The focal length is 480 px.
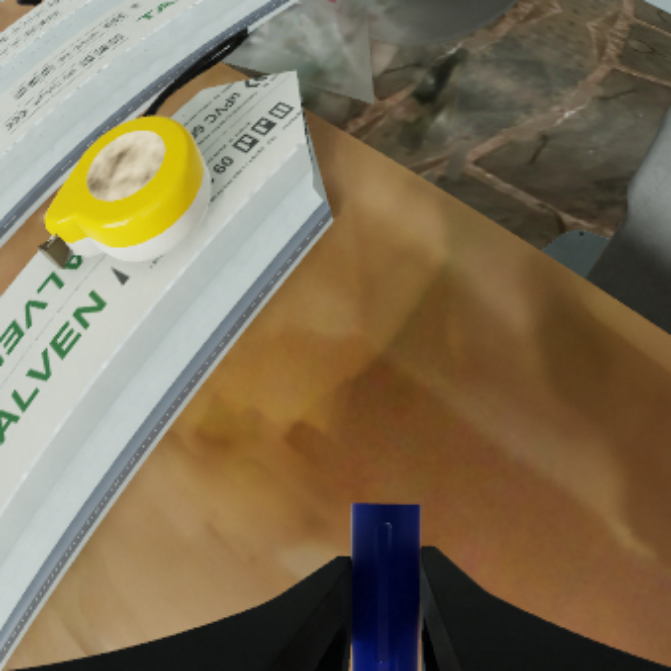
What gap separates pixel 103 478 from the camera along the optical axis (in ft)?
0.622

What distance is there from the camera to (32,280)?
0.200 metres

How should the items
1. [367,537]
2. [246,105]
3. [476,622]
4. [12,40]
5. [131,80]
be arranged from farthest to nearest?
[12,40], [131,80], [246,105], [367,537], [476,622]

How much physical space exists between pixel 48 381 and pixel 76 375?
1.5 cm

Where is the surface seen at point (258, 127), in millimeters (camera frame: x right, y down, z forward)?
(-40, -99, 216)

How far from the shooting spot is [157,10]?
27.8 cm

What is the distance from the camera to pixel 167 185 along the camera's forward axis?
0.170 m

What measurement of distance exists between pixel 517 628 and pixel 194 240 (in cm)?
18.5

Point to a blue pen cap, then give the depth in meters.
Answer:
(386, 527), 0.090 meters

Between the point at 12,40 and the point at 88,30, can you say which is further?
the point at 12,40

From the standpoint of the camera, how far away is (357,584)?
90mm

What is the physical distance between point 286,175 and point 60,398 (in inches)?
5.57

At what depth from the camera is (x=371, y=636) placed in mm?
84

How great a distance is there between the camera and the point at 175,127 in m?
0.182

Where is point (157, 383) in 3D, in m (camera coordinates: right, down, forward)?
(-0.079, 0.023, 0.204)

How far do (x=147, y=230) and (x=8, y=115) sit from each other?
0.203 meters

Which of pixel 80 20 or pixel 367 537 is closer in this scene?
pixel 367 537

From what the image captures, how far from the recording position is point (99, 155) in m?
0.182
